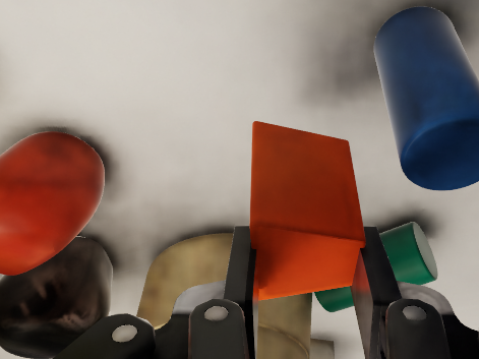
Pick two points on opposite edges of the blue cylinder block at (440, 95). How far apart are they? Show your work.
Real size ≈ 2.8 cm
Edges: (389, 120), (477, 78)
Size in pixels = sqrt((477 - 389)^2 + (120 - 78)^2) = 98 px
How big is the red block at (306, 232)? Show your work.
Real size ≈ 5.1 cm
Edges: (292, 128), (315, 291)
Size in pixels = sqrt((315 - 292)^2 + (291 - 128)^2) = 165 px
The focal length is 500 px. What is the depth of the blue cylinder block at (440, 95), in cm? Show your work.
Distance from the camera = focal length * real size / size in pixels = 500 * 2.8 / 98 = 14.3 cm
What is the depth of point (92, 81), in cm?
19.7
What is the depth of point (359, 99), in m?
0.20
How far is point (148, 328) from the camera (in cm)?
10.2
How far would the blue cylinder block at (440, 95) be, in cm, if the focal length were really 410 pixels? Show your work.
Distance from the camera = focal length * real size / size in pixels = 410 * 2.8 / 98 = 11.7 cm
